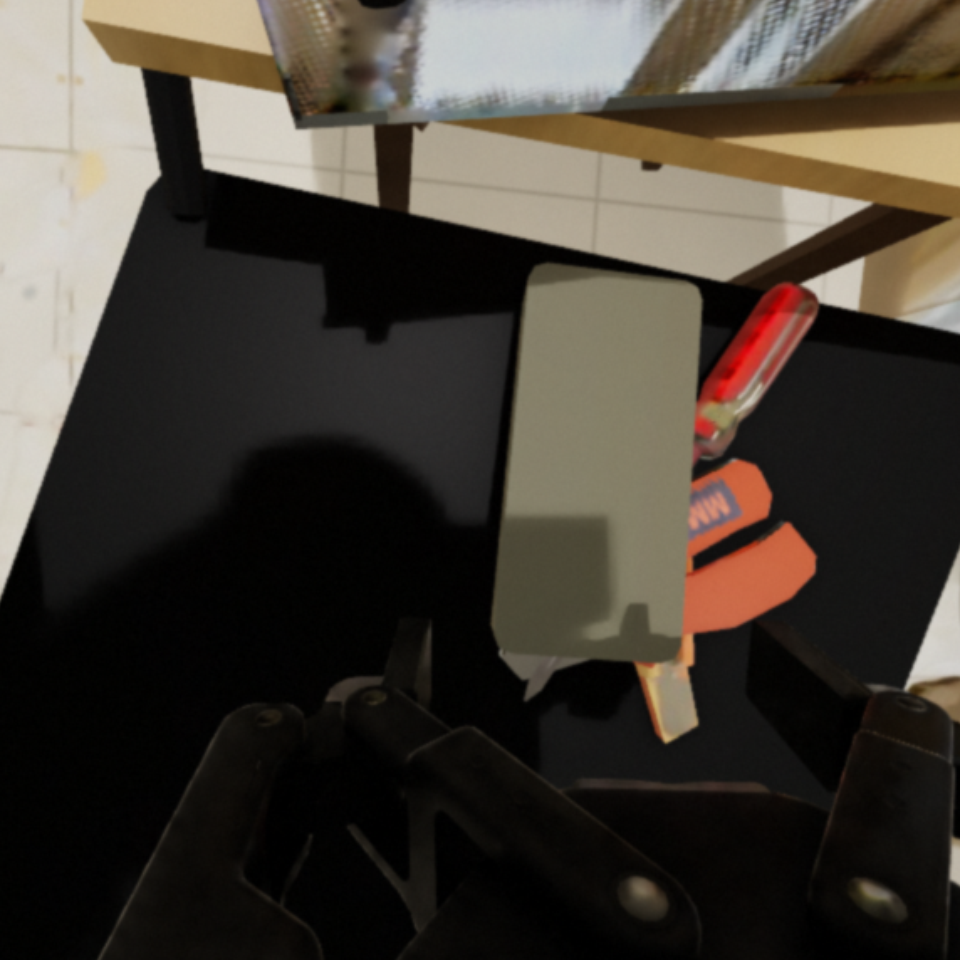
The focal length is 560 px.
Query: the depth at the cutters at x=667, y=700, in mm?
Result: 284 mm.
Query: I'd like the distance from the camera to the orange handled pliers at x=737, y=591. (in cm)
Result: 27.2 cm.
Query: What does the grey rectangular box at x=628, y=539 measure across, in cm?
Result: 7.8 cm.
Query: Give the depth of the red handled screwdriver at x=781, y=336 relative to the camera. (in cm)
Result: 26.4 cm.
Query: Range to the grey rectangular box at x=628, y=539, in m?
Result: 0.234 m.
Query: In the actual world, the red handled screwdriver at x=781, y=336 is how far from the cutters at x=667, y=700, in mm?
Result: 186 mm.
